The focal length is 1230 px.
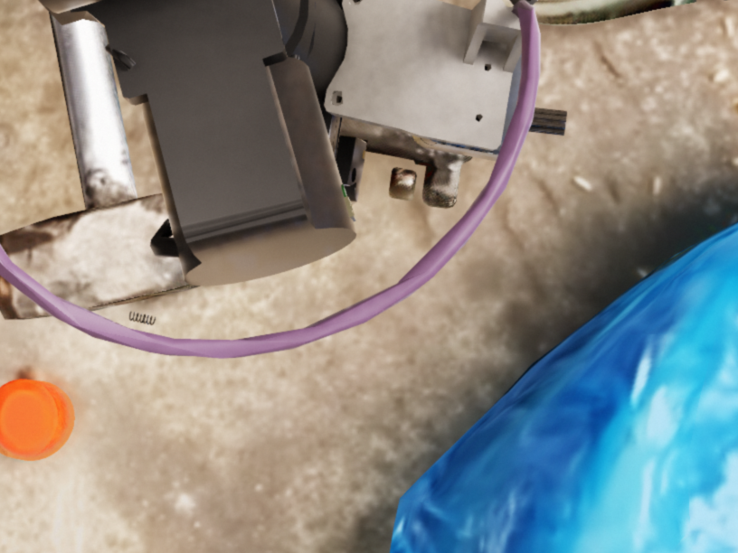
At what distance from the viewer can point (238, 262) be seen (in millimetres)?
385

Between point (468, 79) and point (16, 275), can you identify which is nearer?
point (16, 275)

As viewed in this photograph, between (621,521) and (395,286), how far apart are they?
0.10 meters

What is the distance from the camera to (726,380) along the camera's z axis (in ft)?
1.12

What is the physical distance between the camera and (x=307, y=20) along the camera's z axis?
0.43 meters

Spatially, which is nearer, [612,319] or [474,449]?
[474,449]

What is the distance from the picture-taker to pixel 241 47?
359 millimetres

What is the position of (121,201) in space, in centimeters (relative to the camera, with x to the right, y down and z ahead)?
(-11.4, -3.5, 56.5)

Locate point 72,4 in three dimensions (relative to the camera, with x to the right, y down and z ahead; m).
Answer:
(-0.082, -0.075, 0.337)

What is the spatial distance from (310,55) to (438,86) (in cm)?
5.2

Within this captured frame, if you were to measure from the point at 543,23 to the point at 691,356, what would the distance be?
0.27 m

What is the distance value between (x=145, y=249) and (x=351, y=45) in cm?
14.5

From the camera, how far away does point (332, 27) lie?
0.46m

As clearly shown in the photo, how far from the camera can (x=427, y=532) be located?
42.8 cm

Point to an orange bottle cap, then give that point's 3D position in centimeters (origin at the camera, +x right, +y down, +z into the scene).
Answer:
(45, 407), at (-14.9, 6.0, 57.3)

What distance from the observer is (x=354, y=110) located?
0.47 m

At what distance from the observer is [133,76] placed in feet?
1.18

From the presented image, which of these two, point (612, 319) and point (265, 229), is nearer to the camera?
point (265, 229)
